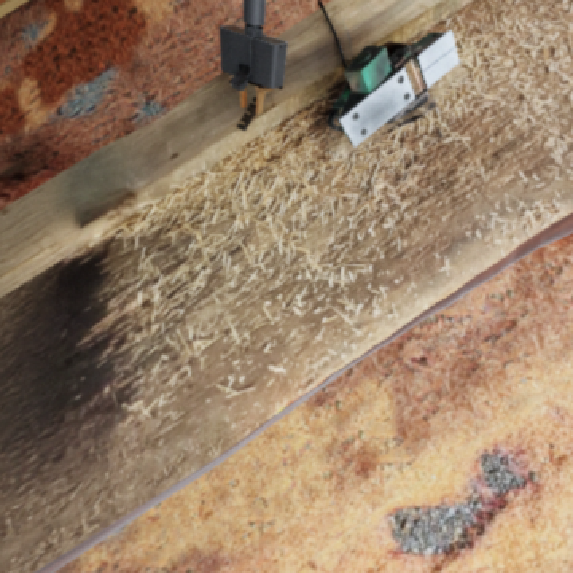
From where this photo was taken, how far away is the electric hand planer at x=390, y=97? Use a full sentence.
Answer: The range from the camera to the electric hand planer at x=390, y=97 is 65.5 cm.
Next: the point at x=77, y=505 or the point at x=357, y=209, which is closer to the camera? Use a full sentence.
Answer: Comparing the point at x=77, y=505 with the point at x=357, y=209, the nearer to the camera is the point at x=357, y=209.
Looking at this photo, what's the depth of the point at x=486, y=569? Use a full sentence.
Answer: The distance between the lens and the point at x=486, y=569 is 136.4 cm.
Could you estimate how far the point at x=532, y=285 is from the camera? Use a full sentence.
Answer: Seen from the camera, the point at x=532, y=285 lies at a depth of 133.2 cm.
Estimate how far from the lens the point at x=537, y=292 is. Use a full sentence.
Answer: The point at x=537, y=292 lies at roughly 132.5 cm from the camera.
